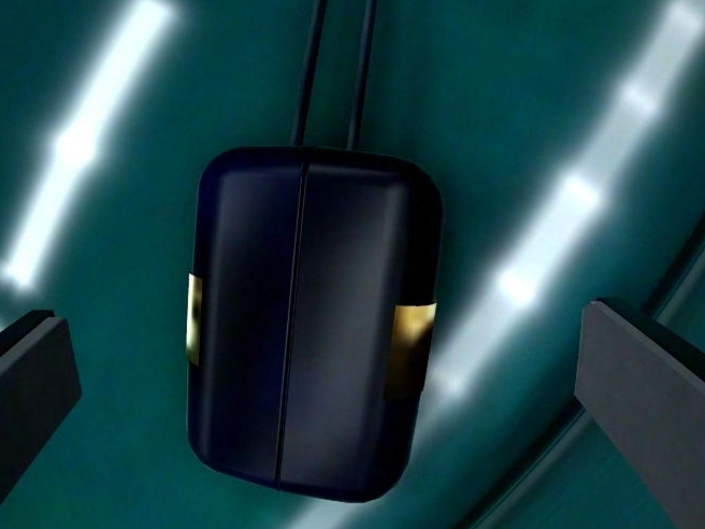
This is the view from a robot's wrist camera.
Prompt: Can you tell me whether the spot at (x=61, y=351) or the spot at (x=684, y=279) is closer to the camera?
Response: the spot at (x=61, y=351)

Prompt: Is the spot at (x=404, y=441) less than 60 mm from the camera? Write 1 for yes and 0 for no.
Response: 0

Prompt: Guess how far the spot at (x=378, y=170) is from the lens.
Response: 114 mm or so.

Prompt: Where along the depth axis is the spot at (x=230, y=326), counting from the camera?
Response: Roughly 123 mm.

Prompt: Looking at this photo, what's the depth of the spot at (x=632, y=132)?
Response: Around 127 mm.

